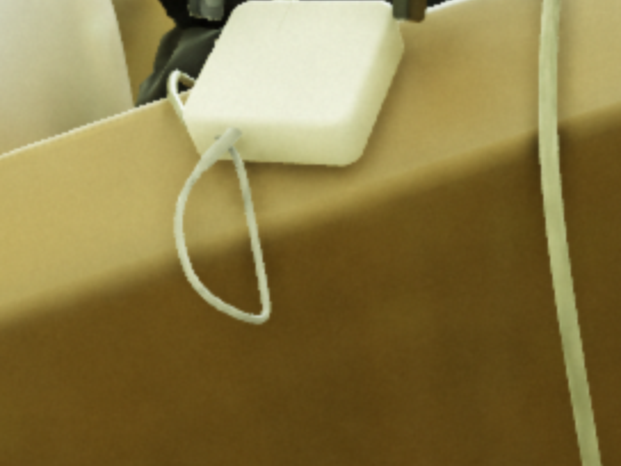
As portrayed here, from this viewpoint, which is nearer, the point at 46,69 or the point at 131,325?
the point at 131,325

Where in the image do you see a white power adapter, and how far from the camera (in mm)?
[295,74], 561 mm

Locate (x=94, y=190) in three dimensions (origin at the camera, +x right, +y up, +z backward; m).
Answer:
(-0.091, 0.018, -0.583)

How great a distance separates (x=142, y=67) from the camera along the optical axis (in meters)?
1.10

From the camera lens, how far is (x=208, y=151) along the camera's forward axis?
0.54 m

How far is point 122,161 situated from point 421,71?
0.430 feet

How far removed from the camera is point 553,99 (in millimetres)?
535

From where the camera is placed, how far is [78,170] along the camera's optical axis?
1.950ft

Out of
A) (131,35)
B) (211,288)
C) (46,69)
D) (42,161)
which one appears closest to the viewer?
(211,288)

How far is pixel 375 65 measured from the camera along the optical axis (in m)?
0.56

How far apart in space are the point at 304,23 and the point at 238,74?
0.04 metres

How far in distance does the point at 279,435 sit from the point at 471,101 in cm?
17.7

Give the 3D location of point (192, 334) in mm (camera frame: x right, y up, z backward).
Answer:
(-49, -42, -574)

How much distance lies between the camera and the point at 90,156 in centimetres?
59.8

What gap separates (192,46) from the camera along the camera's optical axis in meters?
0.78

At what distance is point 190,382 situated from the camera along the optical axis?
594 millimetres

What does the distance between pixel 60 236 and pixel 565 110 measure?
0.21m

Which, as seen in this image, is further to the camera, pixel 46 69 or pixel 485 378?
pixel 46 69
